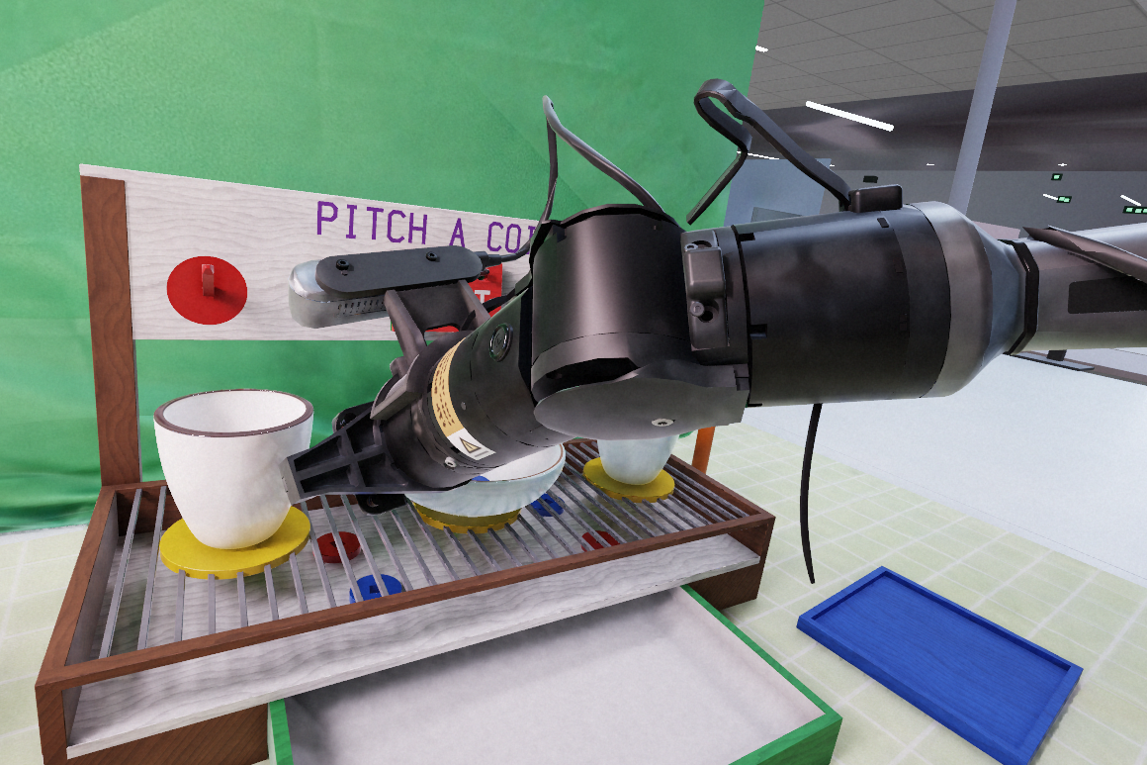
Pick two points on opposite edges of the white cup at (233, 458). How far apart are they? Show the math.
True size: about 9.3 cm
Edges: (233, 388), (233, 549)
Apparent size = 549 - 388 = 161 px
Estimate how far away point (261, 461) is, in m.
0.30
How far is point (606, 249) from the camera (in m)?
0.17
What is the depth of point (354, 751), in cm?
28.5
